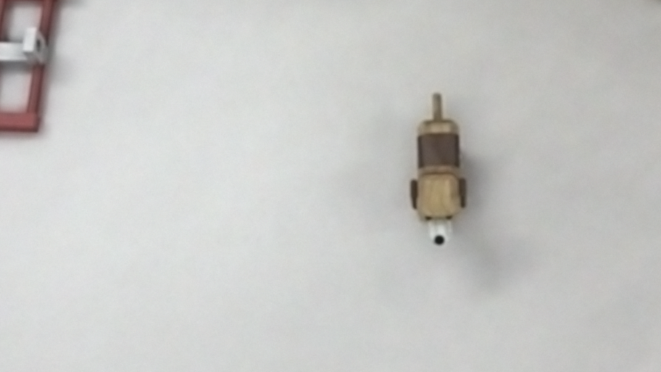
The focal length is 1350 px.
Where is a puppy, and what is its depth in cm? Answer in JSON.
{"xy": [435, 186], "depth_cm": 61.0}
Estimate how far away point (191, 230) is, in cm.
66.9
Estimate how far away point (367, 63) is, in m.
0.687
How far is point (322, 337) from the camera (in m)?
0.644
